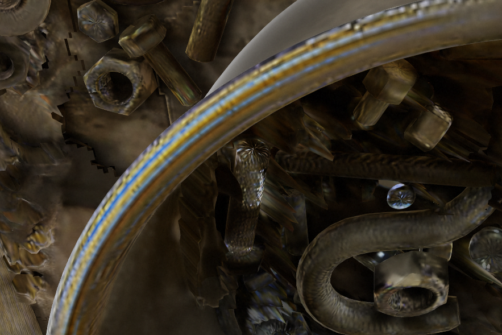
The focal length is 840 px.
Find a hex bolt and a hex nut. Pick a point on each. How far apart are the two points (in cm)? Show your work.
Hex bolt: pixel (158, 57), depth ~ 19.0 cm
Hex nut: pixel (125, 101), depth ~ 19.6 cm
Gap in the image plane ~ 1.3 cm
Depth gap = 19.6 - 19.0 = 0.6 cm
Distance = sqrt(gap in the image plane**2 + depth gap**2) = sqrt(1.3**2 + 0.6**2) = 1.4 cm
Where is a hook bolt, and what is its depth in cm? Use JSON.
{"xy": [407, 236], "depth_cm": 15.1}
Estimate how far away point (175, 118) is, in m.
0.21
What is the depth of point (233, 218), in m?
0.17
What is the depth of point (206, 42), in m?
0.19
